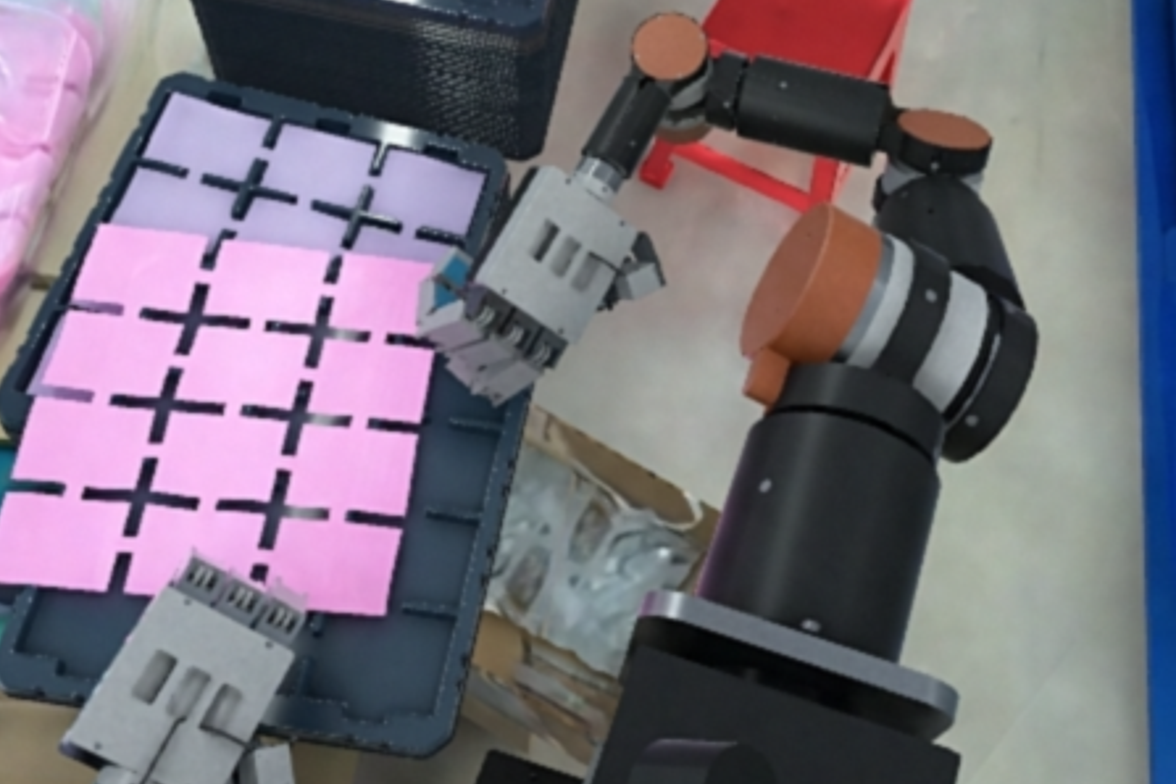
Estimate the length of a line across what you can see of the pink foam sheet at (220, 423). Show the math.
Physical size: about 31.0 cm
Edges: (34, 401), (415, 446)
Size in pixels = sqrt((415 - 34)^2 + (446 - 401)^2) = 384 px
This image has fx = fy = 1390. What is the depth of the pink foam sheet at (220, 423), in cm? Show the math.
Depth = focal length * physical size / size in pixels = 1390 * 31.0 / 384 = 112.2 cm
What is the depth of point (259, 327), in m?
1.203
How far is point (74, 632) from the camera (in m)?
1.070
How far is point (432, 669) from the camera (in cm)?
110.1
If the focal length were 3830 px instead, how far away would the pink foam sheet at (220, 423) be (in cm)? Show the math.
Depth = focal length * physical size / size in pixels = 3830 * 31.0 / 384 = 309.2 cm
